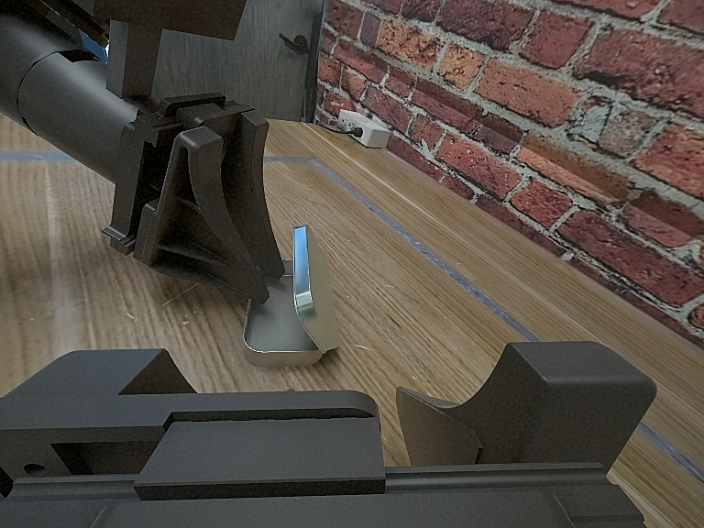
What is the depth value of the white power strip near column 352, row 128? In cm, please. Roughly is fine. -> 68
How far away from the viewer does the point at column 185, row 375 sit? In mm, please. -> 169
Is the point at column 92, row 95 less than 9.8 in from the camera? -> yep
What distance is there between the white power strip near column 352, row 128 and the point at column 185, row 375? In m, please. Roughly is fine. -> 0.67
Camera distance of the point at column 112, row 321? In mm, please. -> 182
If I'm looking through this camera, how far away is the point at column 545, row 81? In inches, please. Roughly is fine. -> 17
